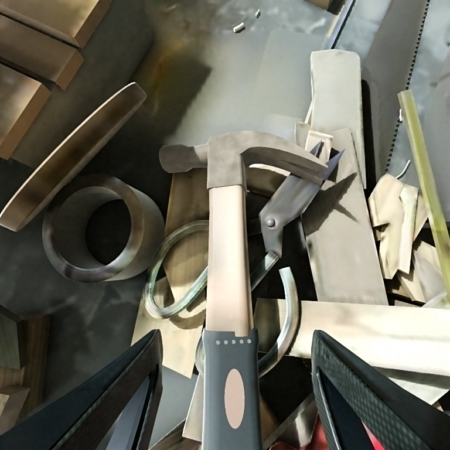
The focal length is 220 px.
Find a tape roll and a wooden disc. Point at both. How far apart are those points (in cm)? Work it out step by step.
Tape roll: at (60, 211), depth: about 20.9 cm
Wooden disc: at (67, 166), depth: about 12.8 cm
Difference across the image: about 6.8 cm
Depth difference = 20.9 - 12.8 = 8.1 cm
Straight-line distance = sqrt(difference across the image^2 + depth difference^2) = sqrt(6.8^2 + 8.1^2) = 10.6 cm
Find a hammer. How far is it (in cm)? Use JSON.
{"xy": [220, 340], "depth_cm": 13.9}
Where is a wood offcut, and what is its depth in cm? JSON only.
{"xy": [312, 136], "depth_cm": 20.4}
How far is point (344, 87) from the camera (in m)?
0.236
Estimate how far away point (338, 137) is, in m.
0.219
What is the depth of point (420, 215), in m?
0.203
